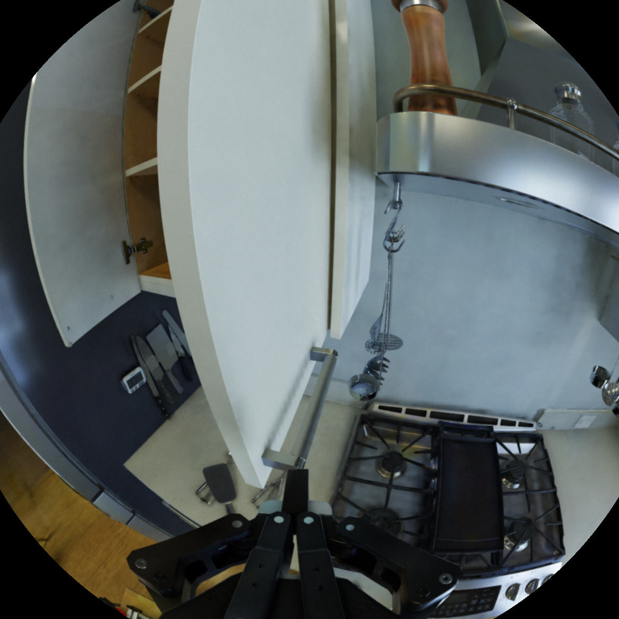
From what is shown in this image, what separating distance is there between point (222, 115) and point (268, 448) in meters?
0.243

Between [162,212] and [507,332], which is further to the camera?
[507,332]

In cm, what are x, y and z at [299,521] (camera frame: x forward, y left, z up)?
(8.2, 0.5, -9.4)

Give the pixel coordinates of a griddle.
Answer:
(477, 508)

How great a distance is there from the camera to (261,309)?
0.529 feet

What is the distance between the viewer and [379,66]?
41.3 cm

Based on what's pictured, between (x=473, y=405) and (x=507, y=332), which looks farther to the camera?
(x=473, y=405)

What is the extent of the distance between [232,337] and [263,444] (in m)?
0.114

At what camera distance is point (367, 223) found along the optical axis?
0.525m

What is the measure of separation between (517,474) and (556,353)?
1.423 ft

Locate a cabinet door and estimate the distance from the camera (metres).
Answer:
(258,119), 0.114 metres

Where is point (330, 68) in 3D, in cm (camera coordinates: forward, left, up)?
(25.0, -3.1, 36.5)

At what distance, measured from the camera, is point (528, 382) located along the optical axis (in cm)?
62.1

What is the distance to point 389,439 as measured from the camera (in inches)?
30.24

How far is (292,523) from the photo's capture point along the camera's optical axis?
0.082 meters

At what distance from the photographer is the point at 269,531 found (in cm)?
7.5

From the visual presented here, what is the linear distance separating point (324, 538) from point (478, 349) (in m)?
0.788

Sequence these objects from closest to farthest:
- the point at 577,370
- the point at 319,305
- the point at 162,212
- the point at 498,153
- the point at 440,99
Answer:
the point at 162,212
the point at 498,153
the point at 440,99
the point at 319,305
the point at 577,370

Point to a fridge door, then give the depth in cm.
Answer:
(94,487), 45.5 cm

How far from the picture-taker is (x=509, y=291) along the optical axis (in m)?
0.549
